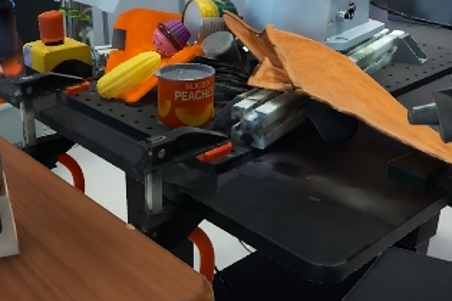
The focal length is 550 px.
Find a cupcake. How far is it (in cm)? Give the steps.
Pixel: (164, 42)
Endpoints: (152, 41), (190, 33)
Apparent size = sqrt((190 - 152)^2 + (41 - 33)^2) = 39 px
Physical size ≈ 5.3 cm
Distance = focal length * physical size / apparent size = 550 * 5.3 / 39 = 74.7 cm
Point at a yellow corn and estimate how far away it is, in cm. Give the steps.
Pixel: (121, 82)
Endpoints: (100, 93), (158, 54)
Apparent size = sqrt((158 - 100)^2 + (93 - 54)^2) = 70 px
Physical size ≈ 8.8 cm
Distance = focal length * physical size / apparent size = 550 * 8.8 / 70 = 69.1 cm
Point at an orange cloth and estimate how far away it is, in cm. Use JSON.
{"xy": [355, 86], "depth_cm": 53.6}
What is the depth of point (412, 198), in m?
0.48
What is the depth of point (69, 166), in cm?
76.3
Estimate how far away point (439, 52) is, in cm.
89.1
